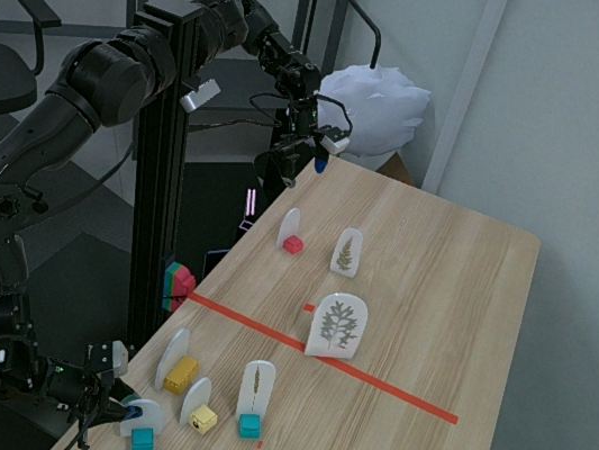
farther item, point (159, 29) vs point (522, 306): point (522, 306)
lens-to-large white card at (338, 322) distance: 118.7 cm
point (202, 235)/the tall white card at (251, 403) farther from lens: point (202, 235)
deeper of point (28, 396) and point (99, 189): point (99, 189)
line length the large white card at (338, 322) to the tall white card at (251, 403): 21.8 cm
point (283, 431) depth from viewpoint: 109.8 cm
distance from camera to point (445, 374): 126.1 cm
